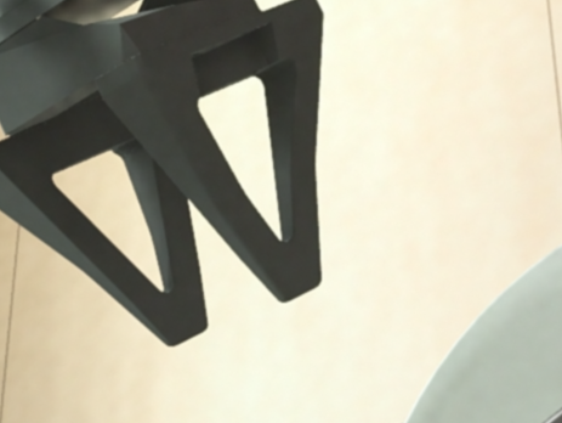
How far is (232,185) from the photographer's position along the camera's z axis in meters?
0.599

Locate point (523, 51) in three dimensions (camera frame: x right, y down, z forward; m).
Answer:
(0.217, -0.143, 2.029)

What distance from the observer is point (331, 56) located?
217.3cm

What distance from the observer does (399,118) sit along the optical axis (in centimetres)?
207.1

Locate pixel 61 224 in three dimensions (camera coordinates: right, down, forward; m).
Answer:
(-0.061, 0.004, 0.638)

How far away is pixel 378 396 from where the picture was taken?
1.896 metres

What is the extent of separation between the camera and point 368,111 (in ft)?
6.891

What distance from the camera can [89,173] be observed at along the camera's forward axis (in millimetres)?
2281

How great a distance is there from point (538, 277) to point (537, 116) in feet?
4.382

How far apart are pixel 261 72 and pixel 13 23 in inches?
2.68

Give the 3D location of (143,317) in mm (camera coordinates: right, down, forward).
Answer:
(-39, 30, 645)

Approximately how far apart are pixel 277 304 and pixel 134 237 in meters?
0.220

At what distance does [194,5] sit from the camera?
59.2 cm

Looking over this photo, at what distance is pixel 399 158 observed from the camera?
2.041 m

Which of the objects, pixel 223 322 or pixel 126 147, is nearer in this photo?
pixel 126 147

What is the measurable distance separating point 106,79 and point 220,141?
5.275 feet

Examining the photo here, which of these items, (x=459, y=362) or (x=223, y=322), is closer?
(x=459, y=362)

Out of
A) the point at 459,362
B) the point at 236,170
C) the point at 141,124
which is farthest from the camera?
the point at 236,170

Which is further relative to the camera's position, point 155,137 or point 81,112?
point 81,112

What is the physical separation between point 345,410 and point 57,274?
0.426 metres

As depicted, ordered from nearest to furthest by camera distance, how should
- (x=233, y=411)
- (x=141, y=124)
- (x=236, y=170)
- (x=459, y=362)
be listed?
(x=141, y=124)
(x=459, y=362)
(x=233, y=411)
(x=236, y=170)

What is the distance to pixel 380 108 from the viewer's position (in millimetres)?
2093

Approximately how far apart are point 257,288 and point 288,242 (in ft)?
4.728
